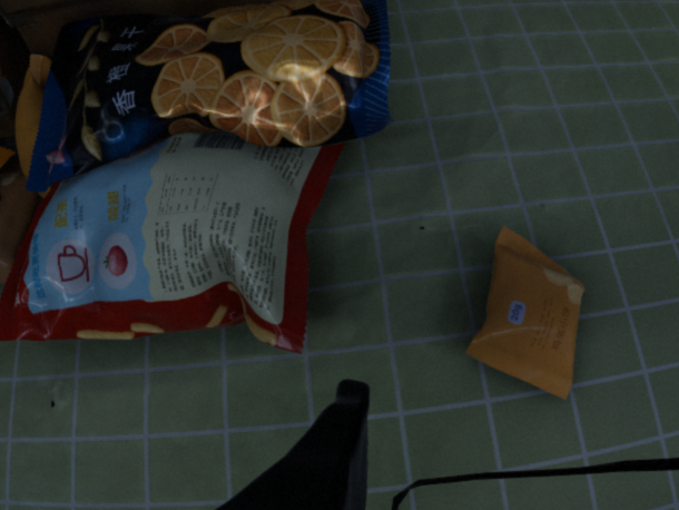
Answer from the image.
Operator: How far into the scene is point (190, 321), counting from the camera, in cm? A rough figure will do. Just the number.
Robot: 31
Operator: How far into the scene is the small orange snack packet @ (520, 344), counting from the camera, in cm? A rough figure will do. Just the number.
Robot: 29
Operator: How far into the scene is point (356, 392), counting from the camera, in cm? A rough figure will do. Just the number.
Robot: 11
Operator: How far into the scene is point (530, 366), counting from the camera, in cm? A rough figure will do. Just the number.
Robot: 30
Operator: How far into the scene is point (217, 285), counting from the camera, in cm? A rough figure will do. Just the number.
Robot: 30
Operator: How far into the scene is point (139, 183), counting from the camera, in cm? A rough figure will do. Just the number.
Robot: 30
